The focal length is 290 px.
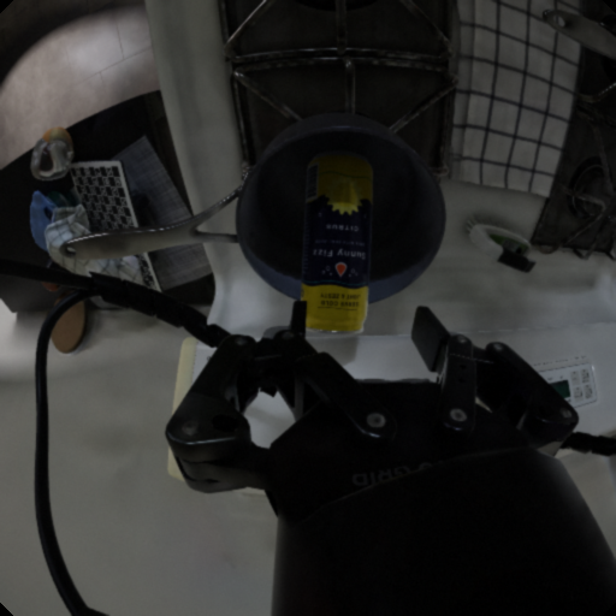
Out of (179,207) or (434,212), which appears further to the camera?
(179,207)

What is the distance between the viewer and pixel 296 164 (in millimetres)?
254

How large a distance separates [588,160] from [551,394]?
41.7cm

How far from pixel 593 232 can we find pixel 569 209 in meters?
0.095

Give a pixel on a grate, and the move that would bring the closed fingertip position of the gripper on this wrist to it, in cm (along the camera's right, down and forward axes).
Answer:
(446,43), offset (8.7, -22.8, -1.4)

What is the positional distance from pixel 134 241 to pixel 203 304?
1.706 feet

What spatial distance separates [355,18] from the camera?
18.2cm

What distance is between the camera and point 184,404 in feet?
0.256

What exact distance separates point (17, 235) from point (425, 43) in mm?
993

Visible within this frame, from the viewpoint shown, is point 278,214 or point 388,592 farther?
point 278,214

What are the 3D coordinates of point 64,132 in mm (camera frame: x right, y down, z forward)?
(-453, -325, 341)

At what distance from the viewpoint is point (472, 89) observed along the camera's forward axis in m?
0.204

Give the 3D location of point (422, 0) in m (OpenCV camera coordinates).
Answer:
(0.112, -0.299, 0.155)

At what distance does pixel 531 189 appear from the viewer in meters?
0.270

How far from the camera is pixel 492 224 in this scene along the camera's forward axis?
31.5 cm

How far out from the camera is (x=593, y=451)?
86mm

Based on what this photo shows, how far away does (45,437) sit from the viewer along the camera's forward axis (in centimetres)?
7.1

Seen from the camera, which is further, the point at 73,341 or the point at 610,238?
the point at 73,341
